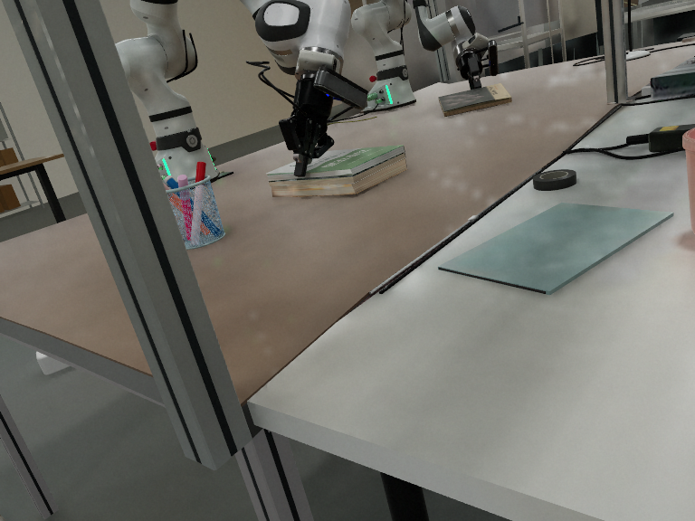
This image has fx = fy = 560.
Please tell me the depth of the mesh pen cup at pixel (203, 242) as seen from the camera.
About 92.2cm from the camera.

Say which is more distant from the camera: the black tape roll at pixel (543, 181) or pixel (401, 111).
Pixel (401, 111) is further.

I'd like the distance from the camera to the pale teal rectangular sheet at pixel (586, 234).
The depth is 60.5cm.

Looking at this photo, what's the depth of pixel (257, 177)?
Roughly 144.3cm from the viewpoint.

What's the z-distance of the book at pixel (366, 172) from the camera?
About 103.1cm from the camera.

Which sits closer to the camera, pixel (384, 162) or pixel (204, 262), in this frame?
That's pixel (204, 262).

